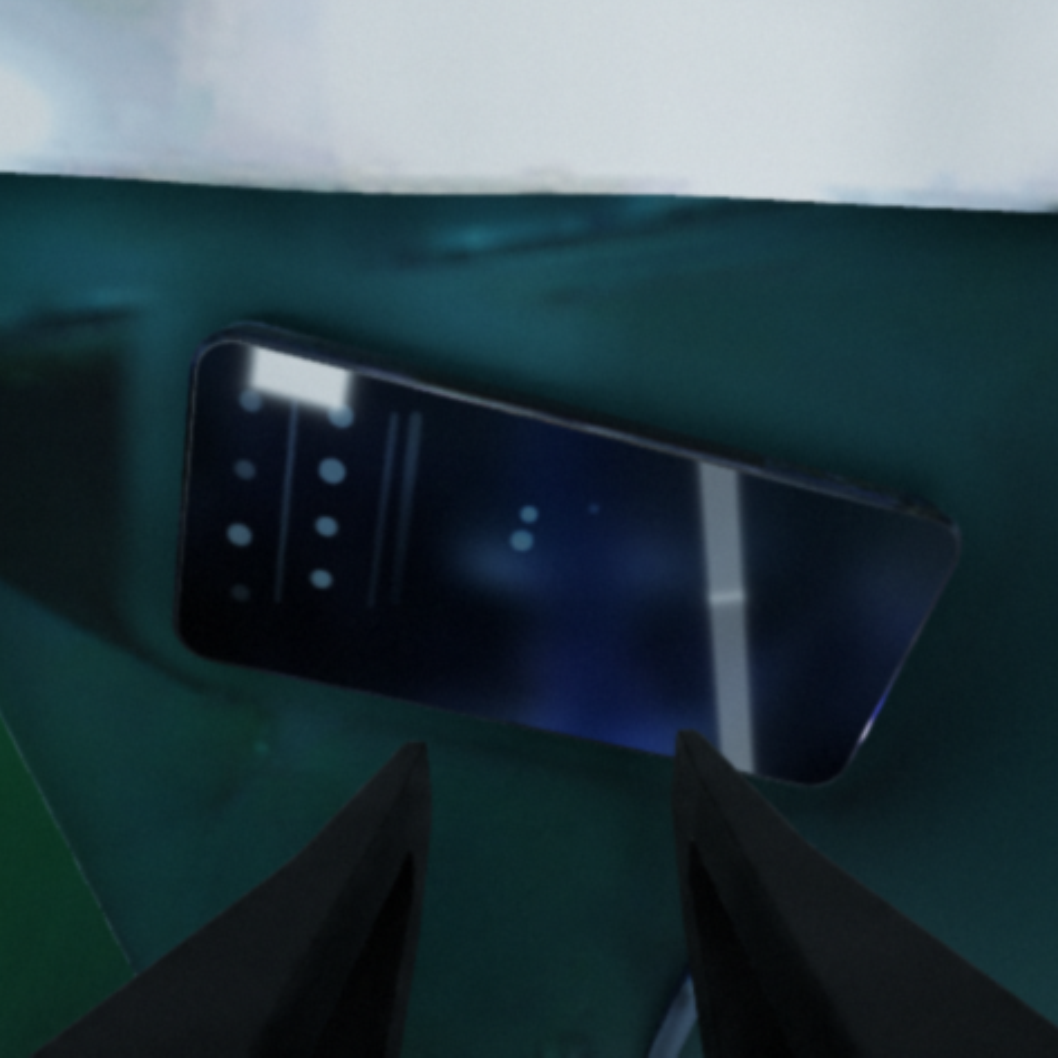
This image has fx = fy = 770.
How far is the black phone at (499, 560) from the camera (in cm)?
16.7
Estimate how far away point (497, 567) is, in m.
0.166
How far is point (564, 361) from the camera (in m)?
0.161
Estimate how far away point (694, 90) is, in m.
0.124
